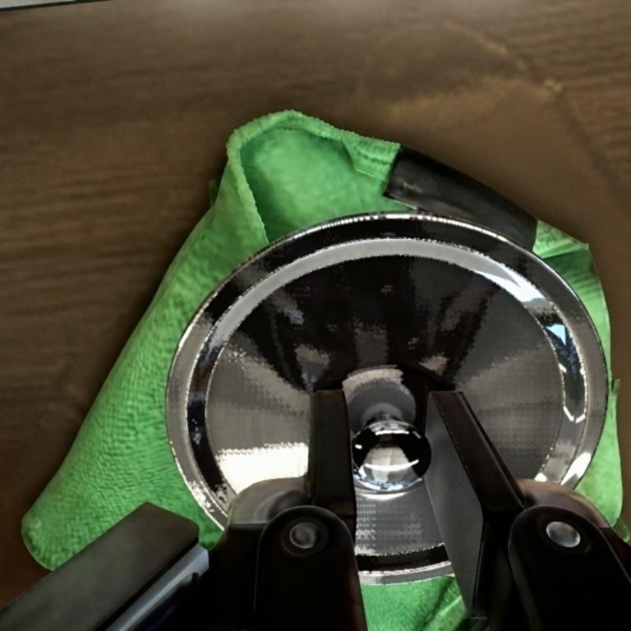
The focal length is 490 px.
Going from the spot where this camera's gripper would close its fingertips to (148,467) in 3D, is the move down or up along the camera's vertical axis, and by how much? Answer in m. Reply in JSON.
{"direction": "down", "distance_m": 0.025}

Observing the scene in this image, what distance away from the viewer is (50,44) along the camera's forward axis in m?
0.131

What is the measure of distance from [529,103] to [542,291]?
0.077m

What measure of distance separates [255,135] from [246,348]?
2.11 inches

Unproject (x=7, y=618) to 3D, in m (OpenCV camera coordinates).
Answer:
(-0.029, 0.029, 0.047)

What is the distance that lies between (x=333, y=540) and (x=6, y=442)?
15.9cm

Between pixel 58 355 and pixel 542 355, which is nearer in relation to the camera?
pixel 542 355

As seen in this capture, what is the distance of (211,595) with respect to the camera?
6.1cm

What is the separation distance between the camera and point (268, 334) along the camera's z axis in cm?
10.3

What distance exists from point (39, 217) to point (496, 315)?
131 millimetres

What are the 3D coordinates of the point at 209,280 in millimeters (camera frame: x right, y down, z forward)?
(-30, -10, 139)

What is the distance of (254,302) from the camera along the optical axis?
100 mm

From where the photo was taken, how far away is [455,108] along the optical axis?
0.471 feet

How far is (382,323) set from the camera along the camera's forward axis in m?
0.101

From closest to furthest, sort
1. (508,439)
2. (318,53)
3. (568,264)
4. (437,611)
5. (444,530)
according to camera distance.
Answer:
(444,530)
(508,439)
(318,53)
(568,264)
(437,611)

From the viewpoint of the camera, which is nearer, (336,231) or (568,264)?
(336,231)

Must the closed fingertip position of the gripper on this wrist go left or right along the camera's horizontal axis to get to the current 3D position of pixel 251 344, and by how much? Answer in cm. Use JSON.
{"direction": "left", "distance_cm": 2.9}

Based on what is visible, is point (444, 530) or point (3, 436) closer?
point (444, 530)

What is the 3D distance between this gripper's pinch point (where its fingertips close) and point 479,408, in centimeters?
2.1

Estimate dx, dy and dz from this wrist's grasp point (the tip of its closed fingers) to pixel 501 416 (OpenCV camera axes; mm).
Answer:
(26, -2, 2)

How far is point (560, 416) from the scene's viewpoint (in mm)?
111

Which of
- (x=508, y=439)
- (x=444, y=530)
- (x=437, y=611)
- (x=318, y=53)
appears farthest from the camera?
(x=437, y=611)

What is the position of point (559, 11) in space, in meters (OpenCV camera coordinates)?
(0.068, -0.084, 0.136)

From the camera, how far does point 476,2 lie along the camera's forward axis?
134mm

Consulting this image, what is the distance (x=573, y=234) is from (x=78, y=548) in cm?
20.3

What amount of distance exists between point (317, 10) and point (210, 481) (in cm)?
12.5

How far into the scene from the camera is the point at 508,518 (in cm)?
7.1
